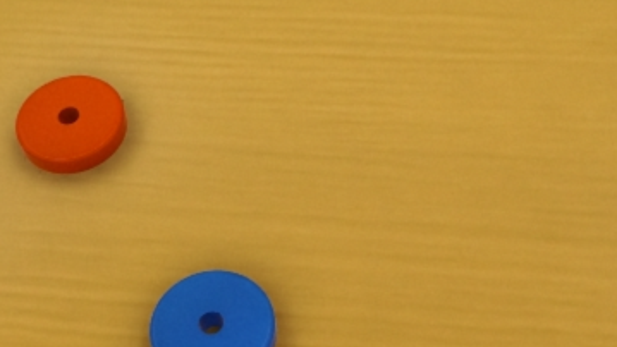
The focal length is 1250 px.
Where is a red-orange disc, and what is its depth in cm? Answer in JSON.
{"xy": [66, 122], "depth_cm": 43.5}
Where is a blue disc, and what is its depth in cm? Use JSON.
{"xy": [169, 335], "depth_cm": 37.2}
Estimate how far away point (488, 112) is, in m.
0.42
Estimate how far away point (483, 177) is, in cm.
40.5
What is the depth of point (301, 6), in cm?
46.0
